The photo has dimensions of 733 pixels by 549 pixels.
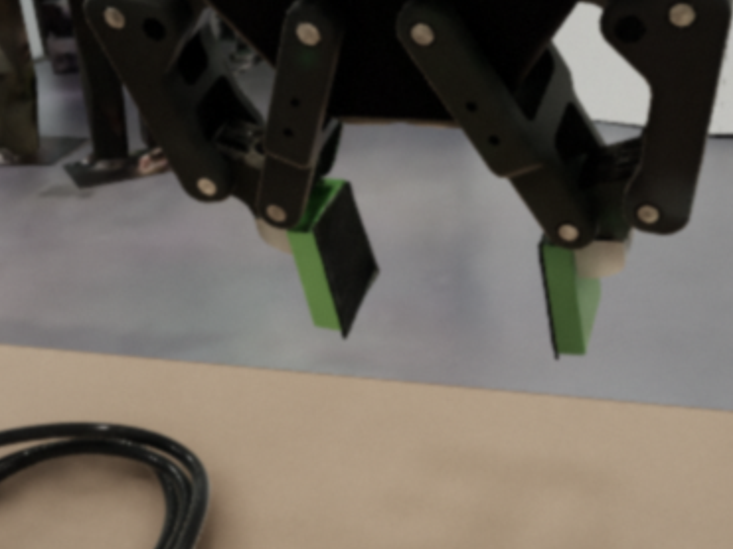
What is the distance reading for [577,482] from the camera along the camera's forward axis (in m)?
0.43

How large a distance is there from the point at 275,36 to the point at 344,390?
0.29m

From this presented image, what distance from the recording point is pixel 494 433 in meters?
0.47

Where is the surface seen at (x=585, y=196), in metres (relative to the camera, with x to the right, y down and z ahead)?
(0.049, -0.017, 0.245)

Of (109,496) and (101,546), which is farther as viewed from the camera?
(109,496)

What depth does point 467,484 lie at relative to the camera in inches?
17.05

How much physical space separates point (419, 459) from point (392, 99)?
0.791ft

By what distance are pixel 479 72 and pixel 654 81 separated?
3.4 centimetres

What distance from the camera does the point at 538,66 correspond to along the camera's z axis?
24.9 cm

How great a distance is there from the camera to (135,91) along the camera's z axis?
0.862 feet

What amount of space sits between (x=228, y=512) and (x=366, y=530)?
57mm

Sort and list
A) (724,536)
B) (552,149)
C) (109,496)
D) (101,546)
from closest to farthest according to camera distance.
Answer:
(552,149) < (724,536) < (101,546) < (109,496)

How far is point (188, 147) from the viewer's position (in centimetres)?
26.9

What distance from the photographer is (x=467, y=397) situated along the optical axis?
49.6cm

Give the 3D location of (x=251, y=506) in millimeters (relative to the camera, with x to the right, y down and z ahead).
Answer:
(-45, 92, 431)

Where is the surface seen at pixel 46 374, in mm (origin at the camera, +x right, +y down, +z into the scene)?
(-161, 50, 552)

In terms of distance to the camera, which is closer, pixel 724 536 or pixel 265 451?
pixel 724 536

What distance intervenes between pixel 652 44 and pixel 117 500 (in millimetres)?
312

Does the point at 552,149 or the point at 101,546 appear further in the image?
the point at 101,546

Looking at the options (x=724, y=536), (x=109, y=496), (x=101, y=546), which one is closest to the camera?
(x=724, y=536)

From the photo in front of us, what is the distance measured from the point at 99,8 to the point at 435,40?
80mm

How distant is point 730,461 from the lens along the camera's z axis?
434 mm

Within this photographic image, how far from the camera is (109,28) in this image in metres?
0.25
